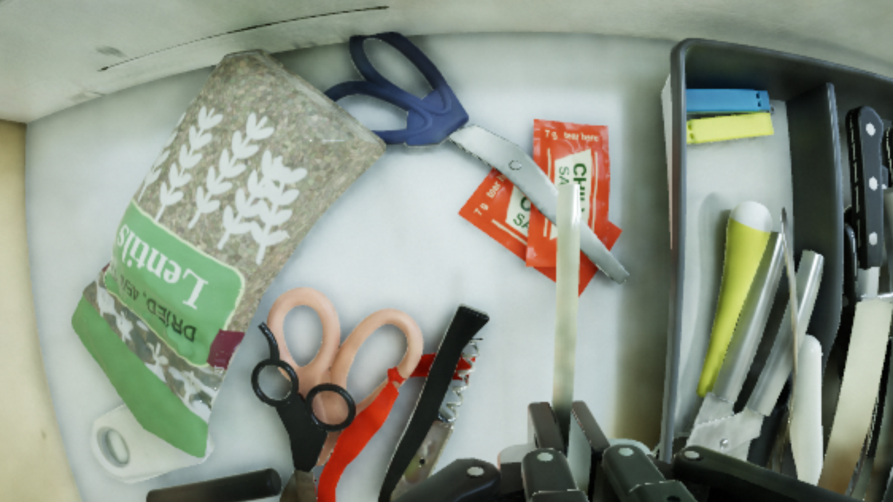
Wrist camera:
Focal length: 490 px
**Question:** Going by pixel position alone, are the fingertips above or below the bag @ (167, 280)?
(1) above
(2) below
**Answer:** (2) below

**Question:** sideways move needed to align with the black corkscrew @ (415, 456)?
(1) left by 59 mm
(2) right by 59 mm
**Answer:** (1) left by 59 mm

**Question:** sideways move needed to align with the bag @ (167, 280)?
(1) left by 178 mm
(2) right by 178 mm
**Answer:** (1) left by 178 mm

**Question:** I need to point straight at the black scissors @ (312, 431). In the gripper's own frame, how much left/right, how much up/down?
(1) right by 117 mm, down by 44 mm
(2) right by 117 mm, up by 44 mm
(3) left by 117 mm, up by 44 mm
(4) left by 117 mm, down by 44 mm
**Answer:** (4) left by 117 mm, down by 44 mm

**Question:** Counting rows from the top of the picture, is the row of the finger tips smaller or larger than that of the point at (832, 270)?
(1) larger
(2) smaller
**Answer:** (1) larger

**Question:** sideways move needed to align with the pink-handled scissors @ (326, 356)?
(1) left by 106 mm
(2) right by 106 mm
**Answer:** (1) left by 106 mm

